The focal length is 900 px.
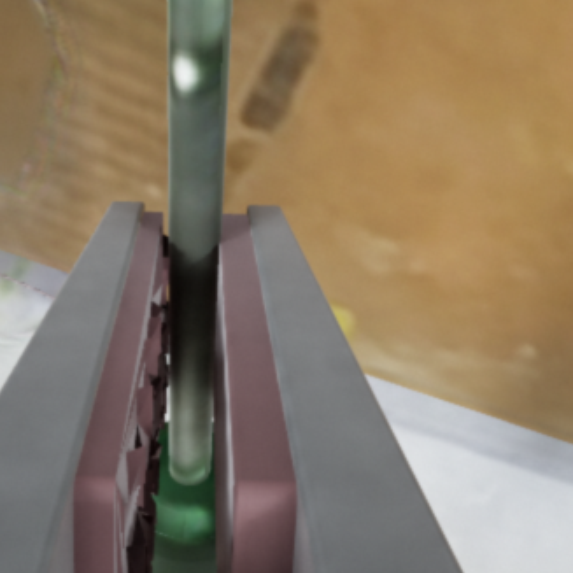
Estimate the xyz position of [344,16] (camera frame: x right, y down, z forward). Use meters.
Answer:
(0.013, -0.061, 0.206)

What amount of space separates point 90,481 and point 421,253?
0.221 meters

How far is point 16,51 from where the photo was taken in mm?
210

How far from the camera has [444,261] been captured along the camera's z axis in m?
0.260

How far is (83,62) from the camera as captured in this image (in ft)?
0.697

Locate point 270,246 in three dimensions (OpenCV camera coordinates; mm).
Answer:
(-1, -4, 80)

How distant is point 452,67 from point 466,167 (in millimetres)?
30

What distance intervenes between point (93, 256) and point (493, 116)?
0.557ft

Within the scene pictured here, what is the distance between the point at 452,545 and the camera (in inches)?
14.70

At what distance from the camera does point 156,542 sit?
10.3cm

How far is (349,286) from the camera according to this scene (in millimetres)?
266

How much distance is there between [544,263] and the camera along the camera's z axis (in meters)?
0.260

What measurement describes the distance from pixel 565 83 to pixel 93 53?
0.111 metres

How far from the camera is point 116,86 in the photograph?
217 mm

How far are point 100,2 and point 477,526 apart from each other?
27.6 cm

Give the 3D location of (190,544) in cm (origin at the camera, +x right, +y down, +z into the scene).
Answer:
(-1.1, 3.0, 10.2)

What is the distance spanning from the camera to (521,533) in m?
0.396
